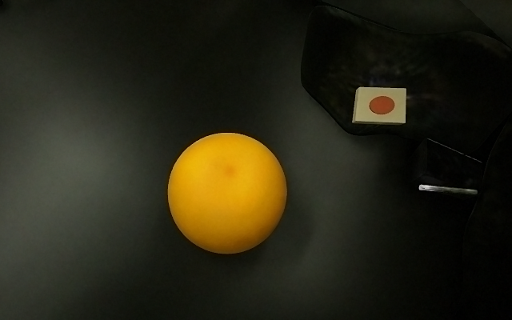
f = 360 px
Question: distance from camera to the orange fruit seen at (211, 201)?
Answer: 8.0 inches

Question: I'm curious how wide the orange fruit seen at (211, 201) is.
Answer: 2.8 inches

